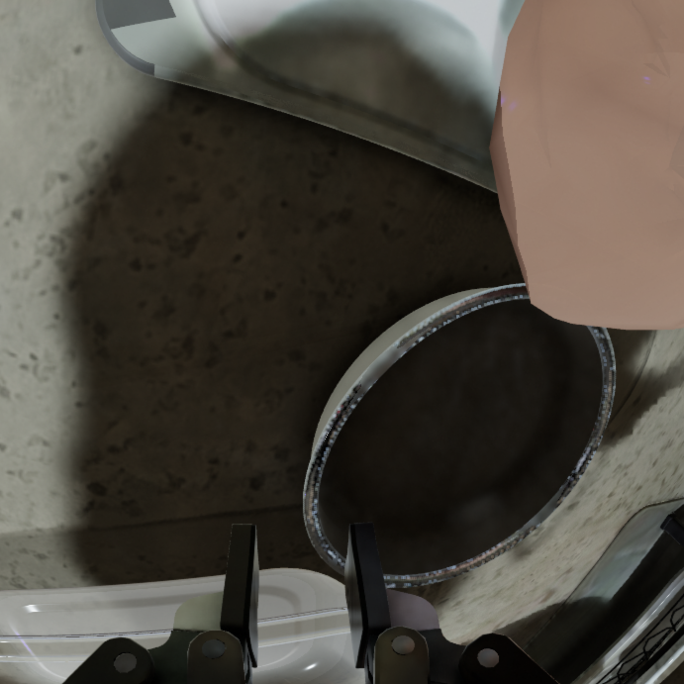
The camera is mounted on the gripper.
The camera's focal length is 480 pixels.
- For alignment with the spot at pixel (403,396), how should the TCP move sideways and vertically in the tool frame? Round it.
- 4 centimeters to the right, 2 centimeters up
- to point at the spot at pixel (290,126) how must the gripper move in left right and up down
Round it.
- 0 centimeters to the left, 11 centimeters up
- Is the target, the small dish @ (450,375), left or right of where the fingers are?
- right
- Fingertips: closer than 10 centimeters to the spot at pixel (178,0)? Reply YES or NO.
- NO
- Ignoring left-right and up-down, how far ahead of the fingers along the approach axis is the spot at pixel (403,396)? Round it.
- about 5 centimeters
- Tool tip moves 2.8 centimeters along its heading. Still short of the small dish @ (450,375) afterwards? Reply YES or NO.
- YES
